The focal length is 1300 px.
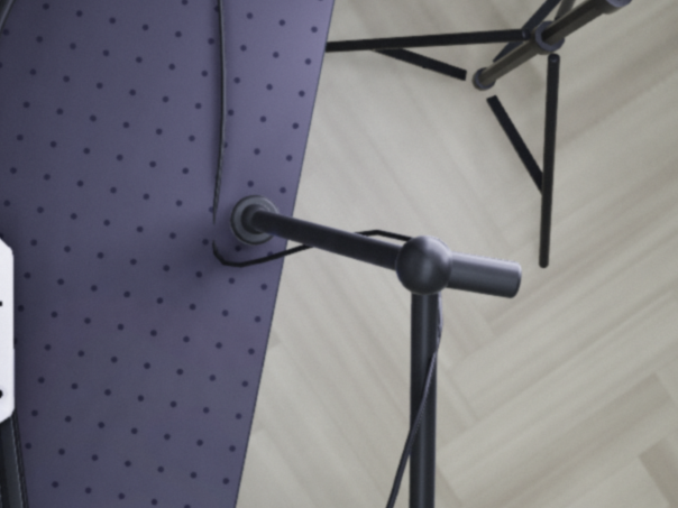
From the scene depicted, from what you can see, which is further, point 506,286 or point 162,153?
point 162,153

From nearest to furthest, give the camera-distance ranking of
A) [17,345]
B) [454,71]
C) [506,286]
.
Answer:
[506,286]
[17,345]
[454,71]

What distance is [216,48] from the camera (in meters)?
1.18

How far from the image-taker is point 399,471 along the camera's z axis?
85.6 centimetres

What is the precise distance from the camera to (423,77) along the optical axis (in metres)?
1.98

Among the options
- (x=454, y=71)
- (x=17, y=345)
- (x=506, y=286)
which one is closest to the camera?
(x=506, y=286)

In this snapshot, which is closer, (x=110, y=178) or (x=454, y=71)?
(x=110, y=178)

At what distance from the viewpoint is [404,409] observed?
77.75 inches

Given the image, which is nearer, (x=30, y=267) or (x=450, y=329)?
(x=30, y=267)

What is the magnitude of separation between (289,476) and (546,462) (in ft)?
1.30

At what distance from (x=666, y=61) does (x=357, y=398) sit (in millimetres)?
711

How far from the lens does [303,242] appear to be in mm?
1035

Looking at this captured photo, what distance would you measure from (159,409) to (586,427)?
1.00m

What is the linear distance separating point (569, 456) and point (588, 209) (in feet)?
1.26

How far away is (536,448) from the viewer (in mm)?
1996

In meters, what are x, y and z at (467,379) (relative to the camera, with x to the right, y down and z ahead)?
(0.197, 0.192, 1.986)

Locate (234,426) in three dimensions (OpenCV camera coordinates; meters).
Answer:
(-0.096, 0.157, 1.181)

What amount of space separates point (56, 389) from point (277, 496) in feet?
2.76

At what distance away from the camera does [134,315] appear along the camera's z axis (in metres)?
1.17

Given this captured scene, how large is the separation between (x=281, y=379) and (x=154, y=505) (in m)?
0.79

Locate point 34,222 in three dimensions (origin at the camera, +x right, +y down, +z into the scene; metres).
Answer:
(-0.273, -0.028, 1.162)

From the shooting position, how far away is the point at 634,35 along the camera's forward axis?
2019 millimetres

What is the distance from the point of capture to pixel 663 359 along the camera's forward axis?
79.48 inches
